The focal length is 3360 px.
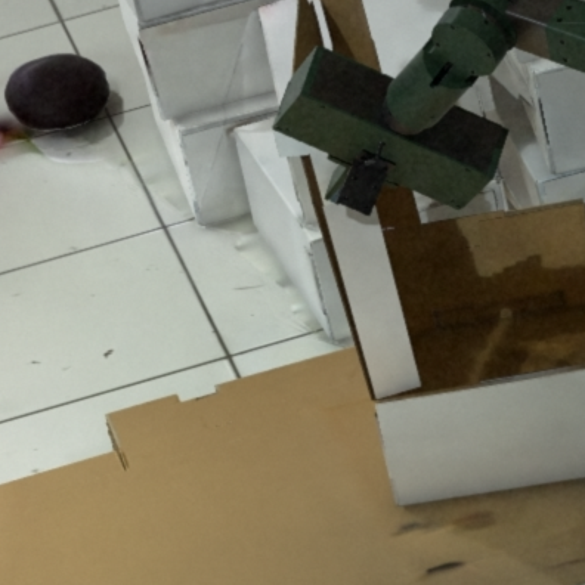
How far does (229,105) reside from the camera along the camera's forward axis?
3338 millimetres

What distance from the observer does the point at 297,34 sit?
2.705 meters

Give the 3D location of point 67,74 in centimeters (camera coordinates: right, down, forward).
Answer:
(-24.4, -23.6, 363.4)

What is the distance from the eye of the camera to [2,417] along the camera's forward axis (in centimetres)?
308.7

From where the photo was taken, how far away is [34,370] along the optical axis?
3157mm

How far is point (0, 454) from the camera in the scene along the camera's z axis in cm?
302.5

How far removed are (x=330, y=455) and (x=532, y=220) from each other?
0.282 metres

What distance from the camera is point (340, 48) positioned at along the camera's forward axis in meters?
2.846

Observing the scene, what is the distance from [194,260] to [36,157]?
0.362 meters

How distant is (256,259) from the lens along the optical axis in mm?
3270

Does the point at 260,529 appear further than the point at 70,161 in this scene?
No

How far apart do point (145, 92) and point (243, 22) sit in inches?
15.68

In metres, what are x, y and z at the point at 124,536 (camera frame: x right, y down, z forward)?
(-0.138, 0.201, 2.765)

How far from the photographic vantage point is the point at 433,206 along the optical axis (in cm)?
306.2

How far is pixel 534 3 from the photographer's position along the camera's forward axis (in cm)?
228.7

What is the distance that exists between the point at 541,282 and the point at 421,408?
0.309m

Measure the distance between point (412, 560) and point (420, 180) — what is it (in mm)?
345

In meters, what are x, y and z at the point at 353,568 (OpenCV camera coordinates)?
(0.048, 0.217, 2.655)

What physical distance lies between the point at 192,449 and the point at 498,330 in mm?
293
